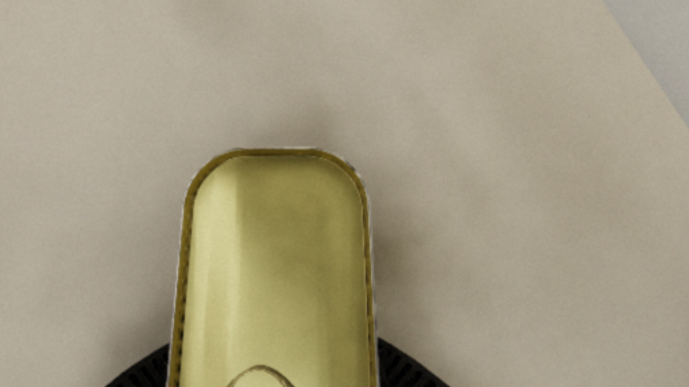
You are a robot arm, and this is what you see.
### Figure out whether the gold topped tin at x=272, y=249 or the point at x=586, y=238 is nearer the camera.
gold topped tin at x=272, y=249

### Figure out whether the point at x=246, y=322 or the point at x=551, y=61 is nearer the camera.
point at x=246, y=322

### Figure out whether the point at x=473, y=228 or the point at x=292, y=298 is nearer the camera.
point at x=292, y=298

